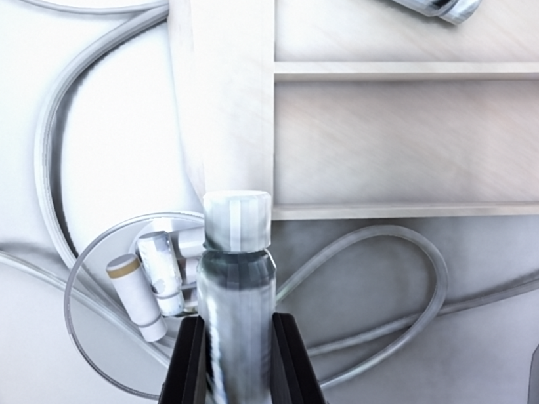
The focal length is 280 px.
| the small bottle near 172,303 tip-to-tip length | 59 mm |
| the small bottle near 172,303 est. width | 21 mm |
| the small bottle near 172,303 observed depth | 190 mm |
